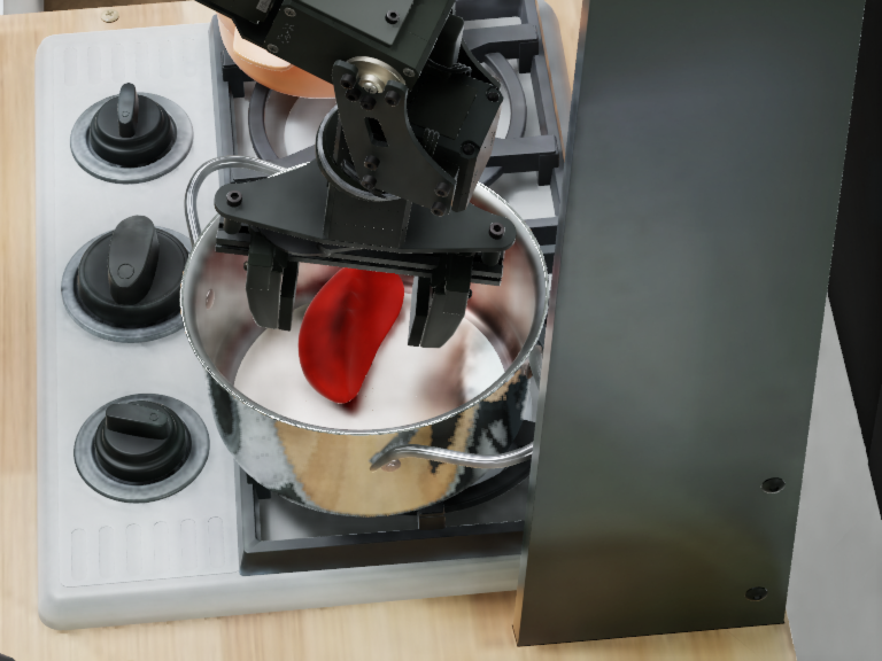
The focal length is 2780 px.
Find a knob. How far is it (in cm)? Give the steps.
Location: (128, 269)
Endpoints: (122, 324), (141, 215)
Apparent size = √((141 - 122)² + (324 - 215)²) = 111 px
Actual size ≈ 4.3 cm
Depth = focal length · actual size / apparent size = 2780 · 4.3 / 111 = 107.7 cm
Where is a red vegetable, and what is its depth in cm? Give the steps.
Location: (362, 302)
Endpoints: (307, 308), (379, 346)
Apparent size = √((379 - 307)² + (346 - 308)²) = 81 px
Actual size ≈ 3.0 cm
Depth = focal length · actual size / apparent size = 2780 · 3.0 / 81 = 103.0 cm
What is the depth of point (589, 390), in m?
0.879
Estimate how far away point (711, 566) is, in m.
0.960
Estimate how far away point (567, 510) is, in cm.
92.7
